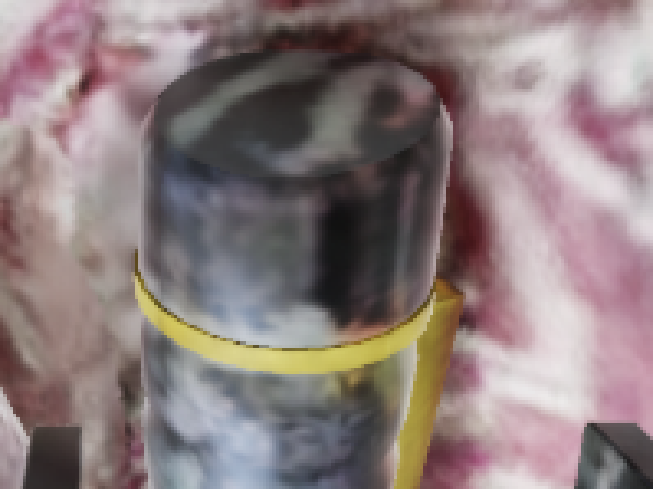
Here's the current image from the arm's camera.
[request] Distance, the spot at <90, 411> to the spot at <421, 352> in centimeters?
[reply] 6.9 cm
[request] Estimate, in the real 3D scene, the distance from the spot at <208, 83> to the spot at <556, 319>. Answer in centimeters.
[reply] 7.6 cm
[request] Which one is closer to the lens, the spot at <349, 106> or the spot at <543, 306>, in this image?
[reply] the spot at <349, 106>
